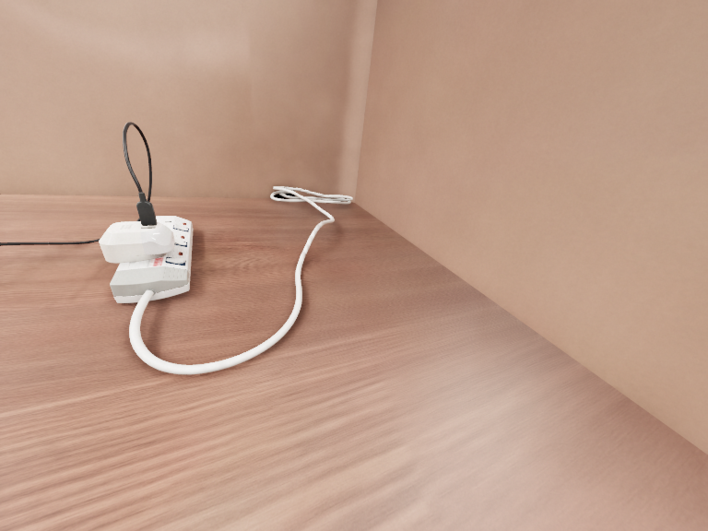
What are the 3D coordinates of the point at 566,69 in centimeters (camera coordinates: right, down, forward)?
(22.7, -21.0, 27.3)

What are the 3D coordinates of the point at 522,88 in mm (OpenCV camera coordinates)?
(207, -219, 314)

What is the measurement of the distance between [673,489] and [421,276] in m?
0.299

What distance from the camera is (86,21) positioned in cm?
41.9

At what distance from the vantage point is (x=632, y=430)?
0.224 meters

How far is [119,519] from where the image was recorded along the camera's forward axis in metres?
0.135

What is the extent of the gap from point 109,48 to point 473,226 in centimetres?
68.9

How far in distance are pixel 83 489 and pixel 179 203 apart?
1.760 ft

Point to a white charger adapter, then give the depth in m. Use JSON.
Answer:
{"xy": [143, 241], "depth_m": 0.290}

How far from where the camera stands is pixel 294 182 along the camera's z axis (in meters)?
0.684

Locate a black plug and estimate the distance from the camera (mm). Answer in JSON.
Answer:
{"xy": [145, 218], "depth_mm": 300}

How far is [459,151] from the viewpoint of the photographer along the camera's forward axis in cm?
40.6

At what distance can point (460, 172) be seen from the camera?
40.8cm

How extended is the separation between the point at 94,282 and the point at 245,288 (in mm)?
165

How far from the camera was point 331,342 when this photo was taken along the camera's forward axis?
264mm

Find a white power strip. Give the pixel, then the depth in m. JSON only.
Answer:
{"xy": [174, 273], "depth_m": 0.294}

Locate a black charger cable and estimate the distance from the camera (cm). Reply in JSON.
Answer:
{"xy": [150, 174], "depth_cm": 37.7}

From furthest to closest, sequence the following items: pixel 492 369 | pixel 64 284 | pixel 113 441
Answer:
pixel 64 284, pixel 492 369, pixel 113 441

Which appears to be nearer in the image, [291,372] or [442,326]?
[291,372]

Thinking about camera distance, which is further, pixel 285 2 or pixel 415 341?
pixel 285 2

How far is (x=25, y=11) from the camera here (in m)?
0.391
